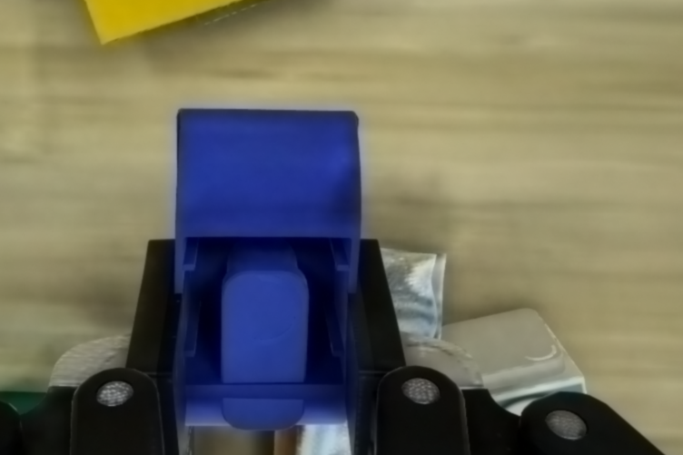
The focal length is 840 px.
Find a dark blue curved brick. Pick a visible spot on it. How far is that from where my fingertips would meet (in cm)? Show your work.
Where the fingertips would meet: at (263, 279), depth ≈ 16.3 cm
Dark blue curved brick: at (262, 262), depth ≈ 14.4 cm
Forward = object depth - fingertip depth = 14.4 - 16.3 = -1.9 cm
Right of the fingertips ≈ 0.0 cm
Down from the fingertips ≈ -0.5 cm
Distance = √(forward² + right² + down²) = √((-1.9)² + 0.0² + (-0.5)²) = 2.0 cm
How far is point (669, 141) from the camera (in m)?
0.215
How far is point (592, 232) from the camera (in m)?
0.223
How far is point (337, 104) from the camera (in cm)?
21.3
